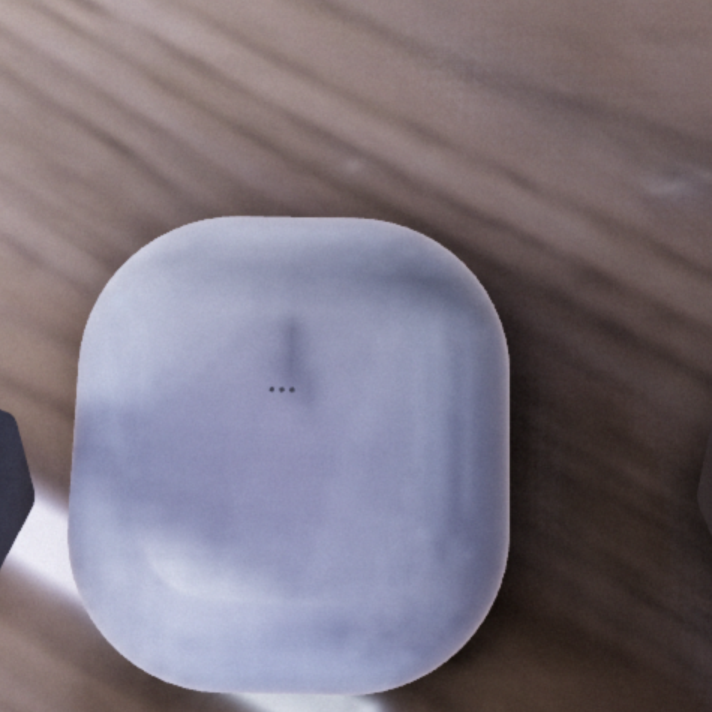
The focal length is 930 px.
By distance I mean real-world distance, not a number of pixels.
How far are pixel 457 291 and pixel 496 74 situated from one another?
43mm

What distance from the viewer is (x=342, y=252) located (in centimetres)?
9.5

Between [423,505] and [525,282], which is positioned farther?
[525,282]

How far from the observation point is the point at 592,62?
124mm

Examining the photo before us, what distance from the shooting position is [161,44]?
12.8 cm

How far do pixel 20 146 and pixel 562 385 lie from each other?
0.078 metres

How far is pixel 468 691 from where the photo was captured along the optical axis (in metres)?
0.110

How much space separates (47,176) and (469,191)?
0.182ft

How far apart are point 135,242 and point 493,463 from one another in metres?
0.058

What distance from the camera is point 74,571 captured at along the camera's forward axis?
3.76 inches

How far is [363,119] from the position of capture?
0.124m

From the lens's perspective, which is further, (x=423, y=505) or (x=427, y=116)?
(x=427, y=116)

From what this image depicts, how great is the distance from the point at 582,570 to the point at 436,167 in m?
0.055

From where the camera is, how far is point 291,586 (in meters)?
0.089

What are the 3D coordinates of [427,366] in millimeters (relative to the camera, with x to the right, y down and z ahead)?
(7, 1, 92)

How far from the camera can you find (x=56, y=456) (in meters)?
0.118

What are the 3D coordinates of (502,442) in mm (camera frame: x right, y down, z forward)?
(15, 9, 96)

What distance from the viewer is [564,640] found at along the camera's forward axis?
0.364ft

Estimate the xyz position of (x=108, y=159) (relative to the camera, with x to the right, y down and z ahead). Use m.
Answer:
(-0.032, -0.026, 0.125)

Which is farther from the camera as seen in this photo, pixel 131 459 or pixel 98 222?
pixel 98 222
